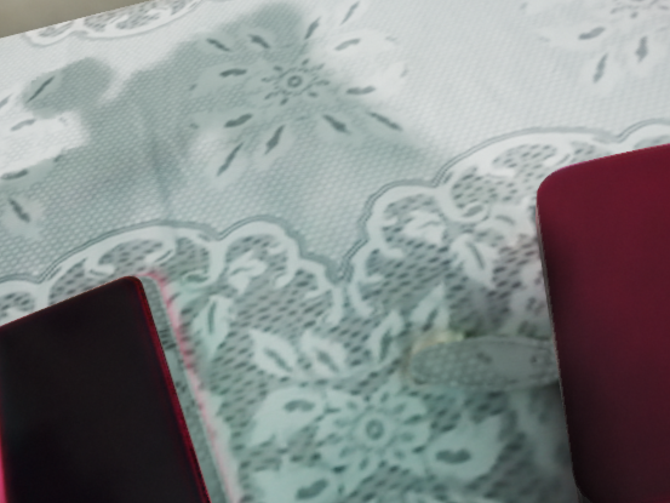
For the log: distance between the spot at pixel column 629, row 496 and the black phone at column 67, row 366 in centimeters?
Approximately 24.4 centimeters.
From the camera, how far is the black phone at column 67, row 366 in centimeters?
I'd say 37.6 centimeters.
distance from the spot at pixel column 524, row 154 to the spot at pixel column 330, row 186 in centimeters?
Around 10.3 centimeters.
Work out whether the spot at pixel column 629, row 496 or the spot at pixel column 336, row 355 is the more distant one.
The spot at pixel column 336, row 355.
The spot at pixel column 402, row 190 from the spot at pixel column 532, row 435, distance in centimeters?
Best guess: 15.4 centimeters.
